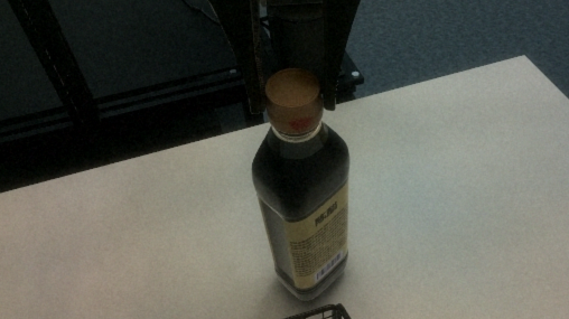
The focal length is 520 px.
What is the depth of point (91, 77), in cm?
70.7
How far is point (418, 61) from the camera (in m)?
1.93
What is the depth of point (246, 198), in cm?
55.6
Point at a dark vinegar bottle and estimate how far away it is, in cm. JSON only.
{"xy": [295, 191], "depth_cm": 32.9}
